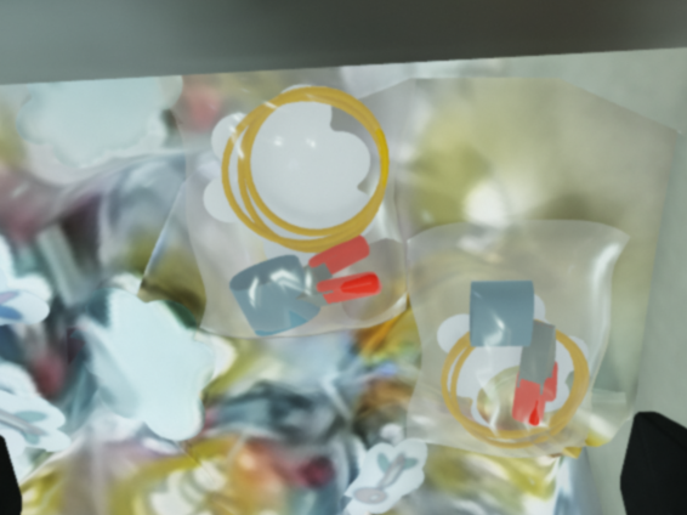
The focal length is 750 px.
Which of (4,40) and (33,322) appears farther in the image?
(33,322)

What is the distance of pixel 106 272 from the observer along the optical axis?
229 mm

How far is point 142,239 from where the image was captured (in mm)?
231

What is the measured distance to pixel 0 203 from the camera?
0.641 feet

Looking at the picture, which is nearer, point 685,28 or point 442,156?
point 685,28

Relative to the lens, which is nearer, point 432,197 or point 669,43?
point 669,43

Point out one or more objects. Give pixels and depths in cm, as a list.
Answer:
- clear kit bag [526, 391]: 22.3 cm

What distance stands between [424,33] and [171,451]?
0.712 ft

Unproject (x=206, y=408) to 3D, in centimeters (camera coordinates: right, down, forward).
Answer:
(-4.5, 5.0, 24.8)

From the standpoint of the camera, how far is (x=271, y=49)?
5.6 centimetres

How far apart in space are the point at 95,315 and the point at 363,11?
0.196m

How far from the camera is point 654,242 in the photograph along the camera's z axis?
220mm

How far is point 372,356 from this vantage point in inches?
9.71

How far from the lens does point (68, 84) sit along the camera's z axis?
18.5 centimetres

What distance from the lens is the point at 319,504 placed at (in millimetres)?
264

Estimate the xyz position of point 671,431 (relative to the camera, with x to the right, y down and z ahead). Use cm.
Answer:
(4.2, 2.2, 9.4)

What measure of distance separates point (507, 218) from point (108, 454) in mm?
153

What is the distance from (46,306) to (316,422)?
0.318ft
